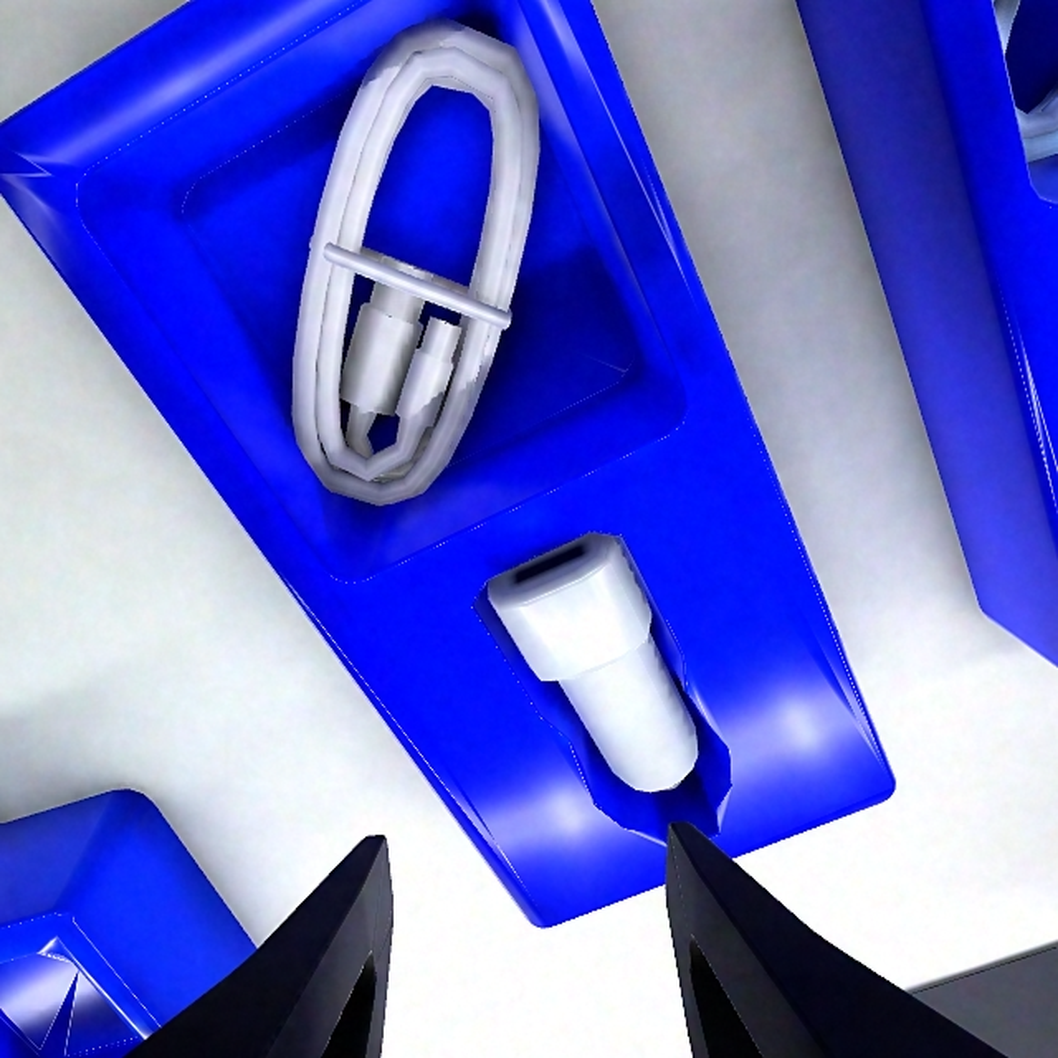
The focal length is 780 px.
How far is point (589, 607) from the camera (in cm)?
12.0
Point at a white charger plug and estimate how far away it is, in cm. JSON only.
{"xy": [645, 738], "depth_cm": 13.7}
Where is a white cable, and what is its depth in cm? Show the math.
Pixel: (440, 367)
Endpoints: (368, 502), (459, 23)
Size in the image = sqrt((459 - 368)^2 + (502 - 23)^2) = 488 px
True size: about 7.4 cm
Distance from the camera = focal length * true size / size in the image = 780 * 7.4 / 488 = 11.8 cm
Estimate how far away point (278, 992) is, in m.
0.068
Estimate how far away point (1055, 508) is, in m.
0.122
